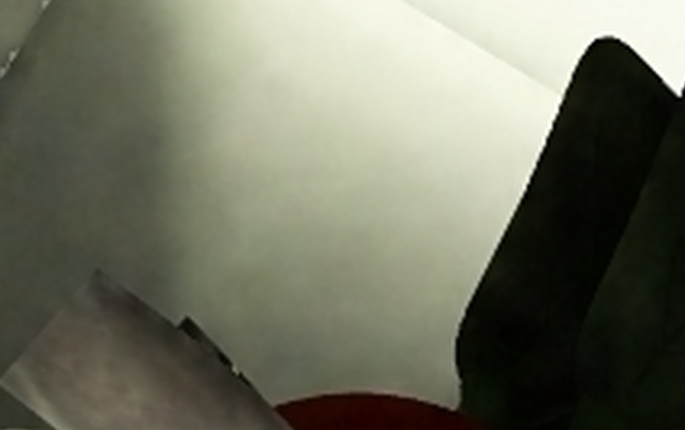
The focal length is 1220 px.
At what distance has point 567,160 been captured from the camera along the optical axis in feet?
0.730

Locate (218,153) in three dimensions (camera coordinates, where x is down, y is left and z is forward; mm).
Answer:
(-16, 32, 322)

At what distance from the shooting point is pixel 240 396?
13.3cm

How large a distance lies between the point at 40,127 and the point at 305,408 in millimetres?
175

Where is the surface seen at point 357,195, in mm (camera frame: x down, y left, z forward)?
(-5, -4, 336)

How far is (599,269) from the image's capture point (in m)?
0.218

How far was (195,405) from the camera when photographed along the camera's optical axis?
132mm

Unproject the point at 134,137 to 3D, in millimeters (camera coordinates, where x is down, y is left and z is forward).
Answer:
(-20, 53, 312)

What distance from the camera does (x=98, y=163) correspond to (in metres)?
0.304

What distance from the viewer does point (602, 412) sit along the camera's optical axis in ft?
0.577

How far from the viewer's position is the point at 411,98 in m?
0.363

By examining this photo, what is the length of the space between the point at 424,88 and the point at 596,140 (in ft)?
0.464

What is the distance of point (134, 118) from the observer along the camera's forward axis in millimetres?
315

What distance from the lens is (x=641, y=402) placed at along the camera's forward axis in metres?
0.180
